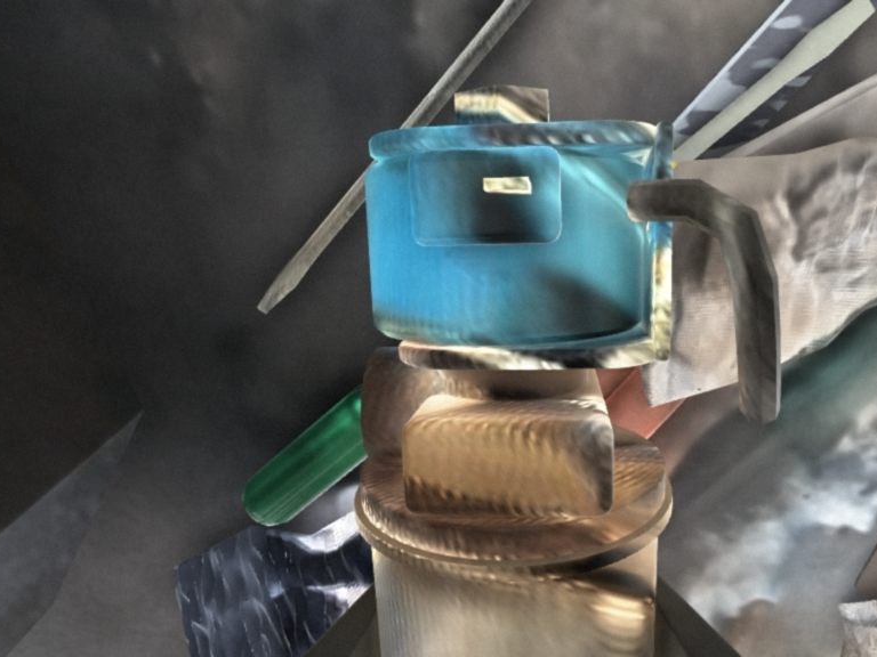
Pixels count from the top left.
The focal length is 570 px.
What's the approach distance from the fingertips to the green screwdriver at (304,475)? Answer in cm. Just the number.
8.2
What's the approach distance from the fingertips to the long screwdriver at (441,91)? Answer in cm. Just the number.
8.8
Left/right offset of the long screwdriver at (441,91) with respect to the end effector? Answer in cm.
left: 2.0
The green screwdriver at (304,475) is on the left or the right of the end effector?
left
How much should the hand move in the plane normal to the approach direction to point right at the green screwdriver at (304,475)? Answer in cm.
left: 7.0; down: 2.8
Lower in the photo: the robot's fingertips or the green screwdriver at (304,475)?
the robot's fingertips
